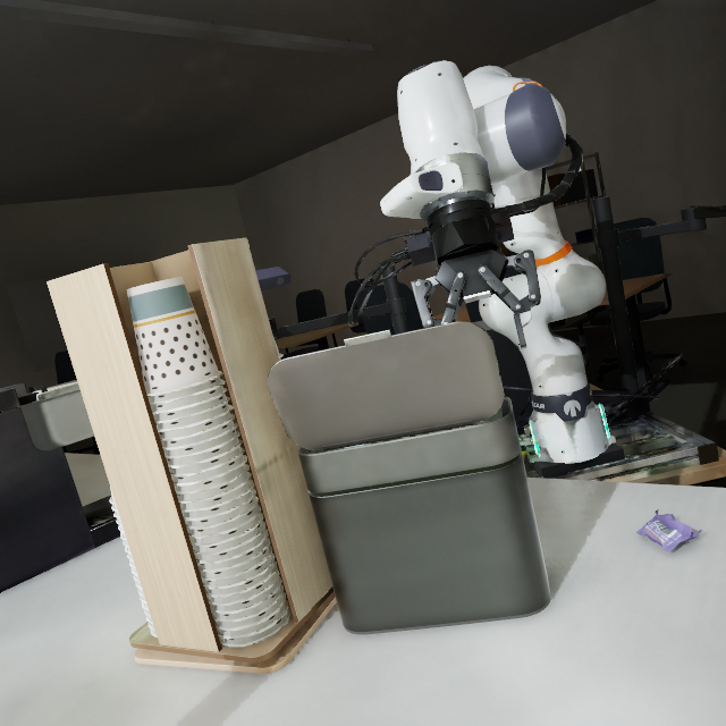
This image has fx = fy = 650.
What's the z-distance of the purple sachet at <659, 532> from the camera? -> I'd estimate 76.8 cm.
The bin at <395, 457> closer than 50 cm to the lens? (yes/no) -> No.
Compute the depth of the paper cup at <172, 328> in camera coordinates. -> I'd say 67.6 cm.
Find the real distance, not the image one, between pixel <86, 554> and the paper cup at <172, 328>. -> The distance is about 74.2 cm.
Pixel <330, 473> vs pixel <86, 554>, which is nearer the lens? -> Going with pixel <330, 473>.
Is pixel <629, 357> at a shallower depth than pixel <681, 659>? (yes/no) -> No.
